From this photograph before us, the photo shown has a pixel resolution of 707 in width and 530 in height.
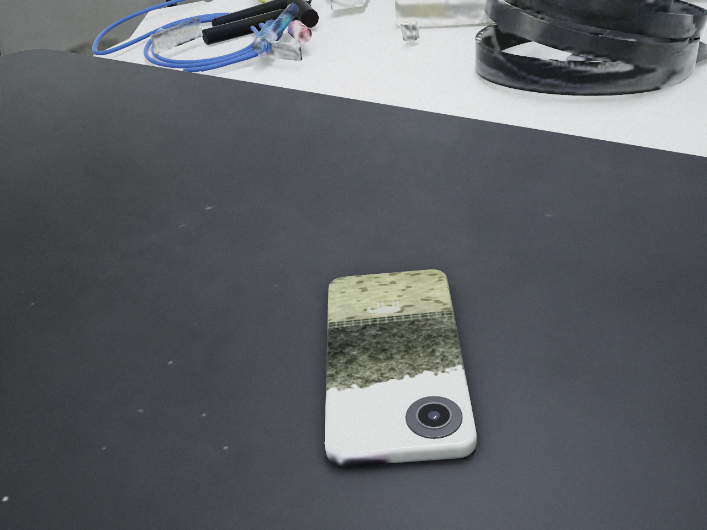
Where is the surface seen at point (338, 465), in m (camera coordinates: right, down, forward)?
(-0.007, 0.100, 0.384)

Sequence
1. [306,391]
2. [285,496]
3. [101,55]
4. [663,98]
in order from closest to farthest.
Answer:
[285,496] < [306,391] < [663,98] < [101,55]

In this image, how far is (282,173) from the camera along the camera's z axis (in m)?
0.645

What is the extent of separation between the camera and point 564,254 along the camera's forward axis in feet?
1.685

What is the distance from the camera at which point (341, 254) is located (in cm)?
53.9

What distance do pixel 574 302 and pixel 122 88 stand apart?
57.6 cm

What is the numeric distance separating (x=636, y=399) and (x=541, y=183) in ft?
0.759

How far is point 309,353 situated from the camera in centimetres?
45.7

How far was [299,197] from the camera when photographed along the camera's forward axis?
610mm

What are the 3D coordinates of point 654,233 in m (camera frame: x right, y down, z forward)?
(0.204, -0.021, 0.523)

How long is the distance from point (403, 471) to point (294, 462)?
5.6 cm

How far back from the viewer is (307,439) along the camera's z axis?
0.403 metres

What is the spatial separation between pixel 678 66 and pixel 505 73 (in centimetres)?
16.6

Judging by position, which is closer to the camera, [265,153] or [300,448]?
[300,448]

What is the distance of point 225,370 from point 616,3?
0.513 metres

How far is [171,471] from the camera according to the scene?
39.3 cm

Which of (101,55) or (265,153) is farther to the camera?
(101,55)

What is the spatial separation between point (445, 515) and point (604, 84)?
1.698 feet

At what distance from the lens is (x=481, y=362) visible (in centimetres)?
43.7

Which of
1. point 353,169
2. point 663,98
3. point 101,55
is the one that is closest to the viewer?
point 353,169

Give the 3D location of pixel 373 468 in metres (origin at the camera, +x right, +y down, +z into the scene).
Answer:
(0.010, 0.101, 0.383)

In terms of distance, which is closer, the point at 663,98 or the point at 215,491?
the point at 215,491

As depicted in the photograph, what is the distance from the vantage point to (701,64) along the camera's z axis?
79.8 centimetres
